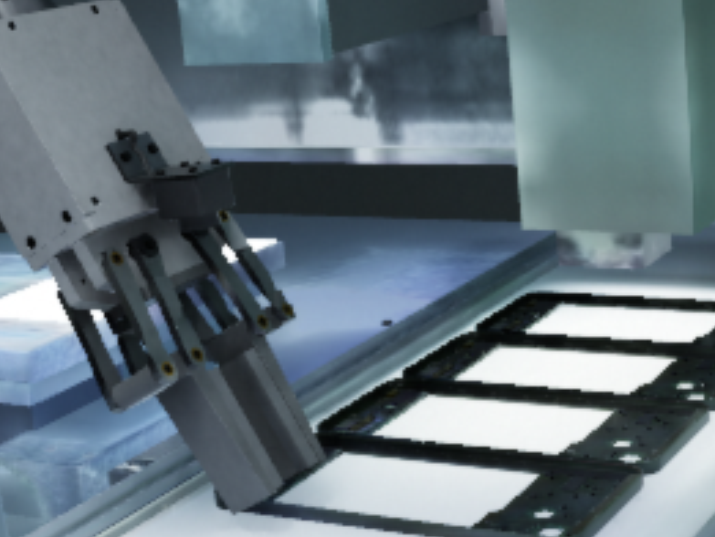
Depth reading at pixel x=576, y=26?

76.7 cm

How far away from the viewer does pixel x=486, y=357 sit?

89.6 cm

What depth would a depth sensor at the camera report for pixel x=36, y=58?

68.3 cm

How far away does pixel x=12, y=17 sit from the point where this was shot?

68.3 cm

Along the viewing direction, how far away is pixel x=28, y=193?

67.4 cm

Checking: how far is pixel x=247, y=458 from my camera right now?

68.1 cm

